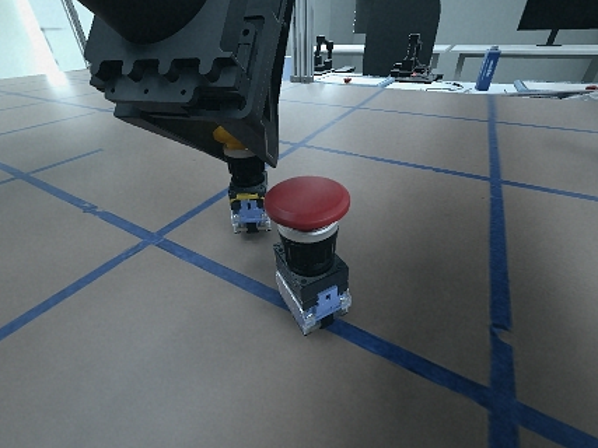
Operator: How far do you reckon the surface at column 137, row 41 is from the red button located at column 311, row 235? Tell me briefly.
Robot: It's about 10.8 cm.
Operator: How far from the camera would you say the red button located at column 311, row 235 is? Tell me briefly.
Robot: It's 11.8 cm away.
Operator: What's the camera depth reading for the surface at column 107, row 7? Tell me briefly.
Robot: Maybe 9.1 cm.
